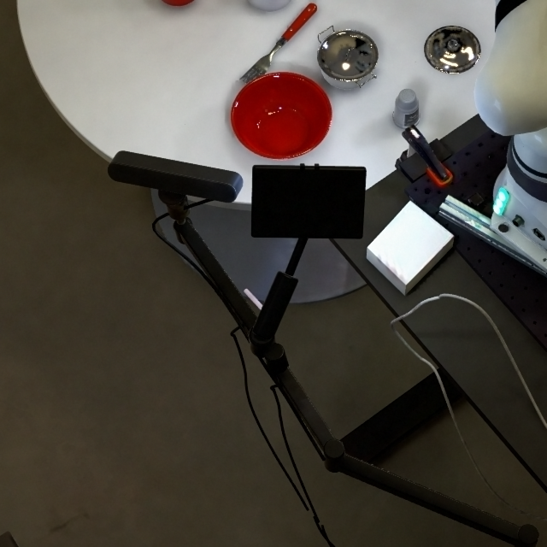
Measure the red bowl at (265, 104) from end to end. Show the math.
Actual size ≈ 16.5 cm
Edges: (230, 115), (332, 115)
Size in pixels = 332 − 230 = 102 px
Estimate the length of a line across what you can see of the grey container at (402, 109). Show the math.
Actual size ≈ 4.1 cm
Edges: (394, 109), (419, 109)
Size in pixels = 419 − 394 = 25 px
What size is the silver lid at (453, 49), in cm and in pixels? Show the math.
Actual size ≈ 9.6 cm
Edges: (423, 49), (481, 49)
Size in pixels = 481 − 423 = 58 px
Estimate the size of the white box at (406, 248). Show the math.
Actual size ≈ 11.1 cm
Edges: (382, 274), (434, 220)
Size in pixels = √((434 − 382)² + (274 − 220)²) = 75 px
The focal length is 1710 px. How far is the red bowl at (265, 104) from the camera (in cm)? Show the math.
Depth = focal length × actual size / size in pixels = 1710 × 16.5 / 102 = 276.6 cm
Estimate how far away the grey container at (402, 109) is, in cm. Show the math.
Depth = focal length × actual size / size in pixels = 1710 × 4.1 / 25 = 280.4 cm
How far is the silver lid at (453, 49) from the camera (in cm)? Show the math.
Depth = focal length × actual size / size in pixels = 1710 × 9.6 / 58 = 283.0 cm
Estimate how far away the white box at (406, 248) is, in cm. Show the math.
Depth = focal length × actual size / size in pixels = 1710 × 11.1 / 75 = 253.1 cm
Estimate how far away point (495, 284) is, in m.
2.539
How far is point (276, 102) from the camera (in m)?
2.822
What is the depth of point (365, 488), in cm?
331.0
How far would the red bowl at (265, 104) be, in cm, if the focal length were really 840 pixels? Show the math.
Depth = focal length × actual size / size in pixels = 840 × 16.5 / 102 = 135.9 cm
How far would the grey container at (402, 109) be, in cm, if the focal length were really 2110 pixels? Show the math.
Depth = focal length × actual size / size in pixels = 2110 × 4.1 / 25 = 346.0 cm
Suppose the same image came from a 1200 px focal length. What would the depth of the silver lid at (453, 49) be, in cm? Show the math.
Depth = focal length × actual size / size in pixels = 1200 × 9.6 / 58 = 198.6 cm
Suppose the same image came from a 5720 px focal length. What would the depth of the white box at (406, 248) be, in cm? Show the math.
Depth = focal length × actual size / size in pixels = 5720 × 11.1 / 75 = 846.6 cm
